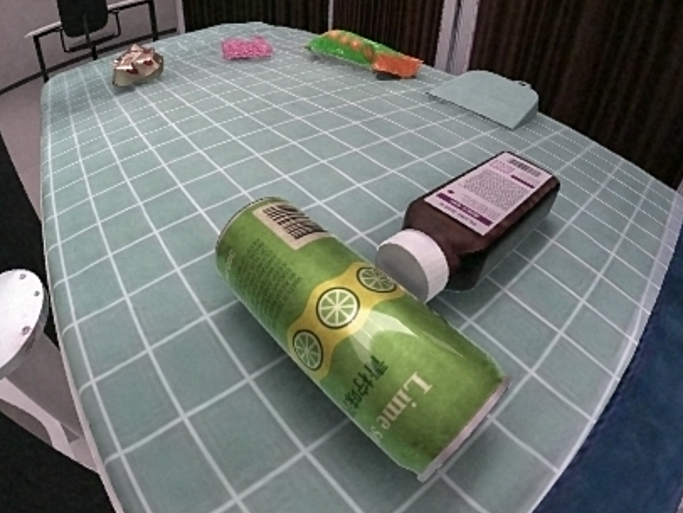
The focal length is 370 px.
range the gold foil bag located at (145, 66) to the brown bottle located at (481, 222) ... 57.2 centimeters.
closest between the green drink can located at (389, 352) and the gold foil bag located at (145, 66) ... The green drink can.
additional distance the light green dustpan located at (481, 96) beyond the brown bottle located at (481, 222) ... 24.2 centimeters.
camera range to point (646, 507) ... 11.5 centimeters.
which nearer point (591, 216) or point (476, 175) ... Point (476, 175).
